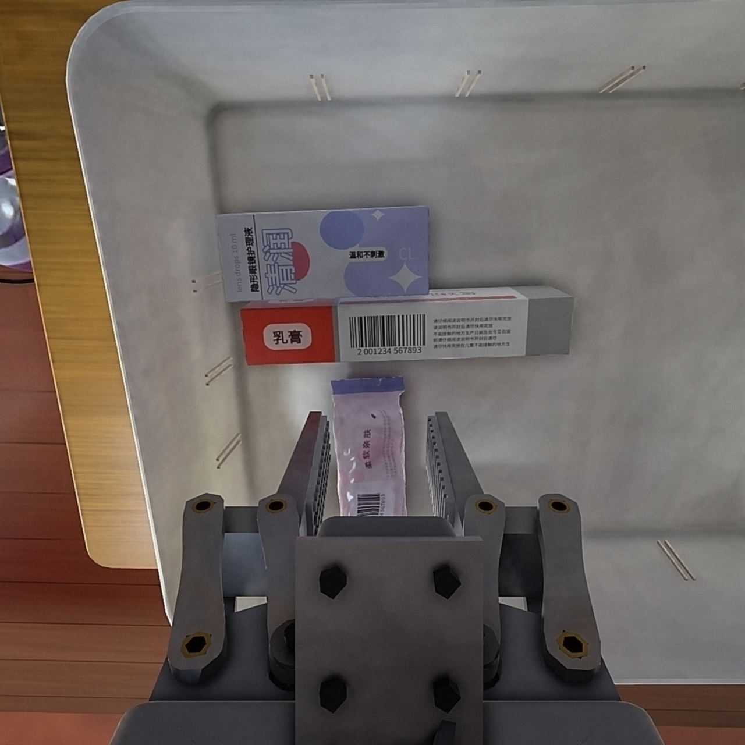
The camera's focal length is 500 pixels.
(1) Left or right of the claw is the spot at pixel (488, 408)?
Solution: Right
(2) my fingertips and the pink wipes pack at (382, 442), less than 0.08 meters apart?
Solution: Yes
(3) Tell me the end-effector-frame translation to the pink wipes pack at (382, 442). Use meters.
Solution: Right: 0.002 meters, down: 0.019 meters, forward: 0.029 meters
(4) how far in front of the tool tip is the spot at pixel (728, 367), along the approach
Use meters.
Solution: 0.061 meters
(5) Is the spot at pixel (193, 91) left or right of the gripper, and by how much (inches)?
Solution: Left: 2.8 inches
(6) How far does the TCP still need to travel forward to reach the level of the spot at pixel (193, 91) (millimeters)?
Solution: 51 millimeters
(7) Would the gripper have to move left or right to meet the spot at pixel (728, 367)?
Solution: Right
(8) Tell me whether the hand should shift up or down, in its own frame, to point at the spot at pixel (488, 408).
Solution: Down
